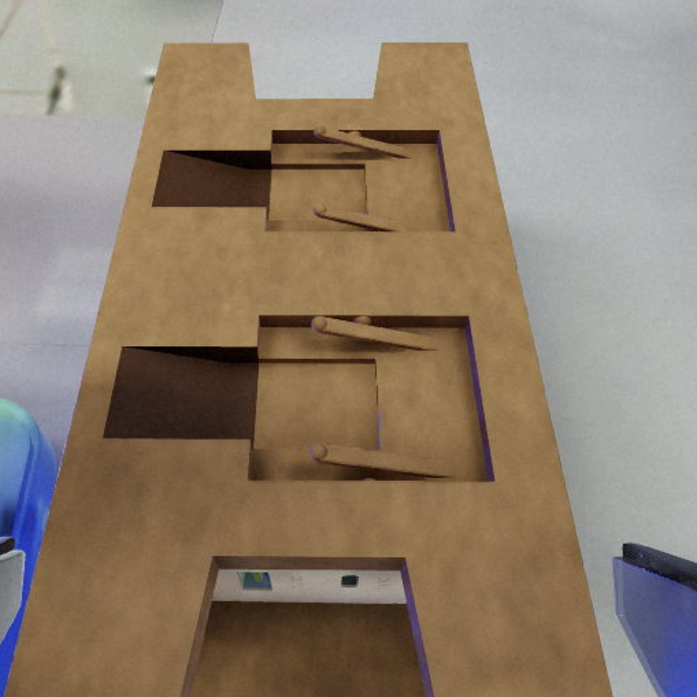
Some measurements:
Does the point at (466, 300) appear on the right-hand side relative to the gripper? Yes.
Does the point at (356, 143) appear on the right-hand side relative to the gripper? Yes.
Check the wrist cam and decide if the hand goes up or down to aim at the point at (315, 238). Up.
What's the remaining forward stroke to the point at (356, 143)? Report lengths in centimetres. 3.0 cm.
